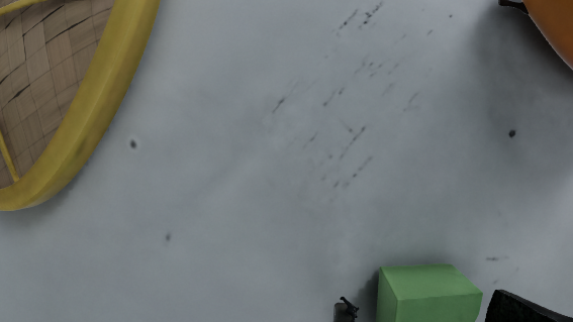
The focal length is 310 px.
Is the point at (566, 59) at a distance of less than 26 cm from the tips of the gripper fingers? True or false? True.
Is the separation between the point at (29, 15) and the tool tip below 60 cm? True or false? True.
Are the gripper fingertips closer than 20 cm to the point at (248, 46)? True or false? True.
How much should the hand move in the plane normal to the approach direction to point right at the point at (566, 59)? 7.5 cm right / 11.3 cm up.
